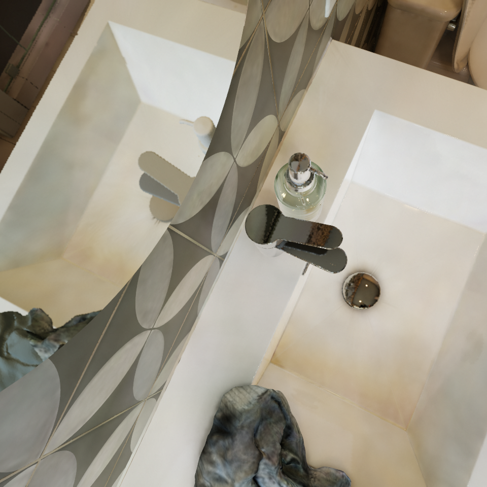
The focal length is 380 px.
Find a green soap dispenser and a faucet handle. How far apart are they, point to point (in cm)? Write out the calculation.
Green soap dispenser: pixel (299, 197), depth ≈ 50.1 cm
Faucet handle: pixel (271, 225), depth ≈ 47.5 cm
Gap across the image ≈ 5.3 cm
Depth gap = 50.1 - 47.5 = 2.6 cm
Distance = sqrt(gap across the image^2 + depth gap^2) = sqrt(5.3^2 + 2.6^2) = 5.9 cm
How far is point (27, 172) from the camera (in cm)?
17.7
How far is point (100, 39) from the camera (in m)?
0.185
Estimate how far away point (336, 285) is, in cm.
72.4
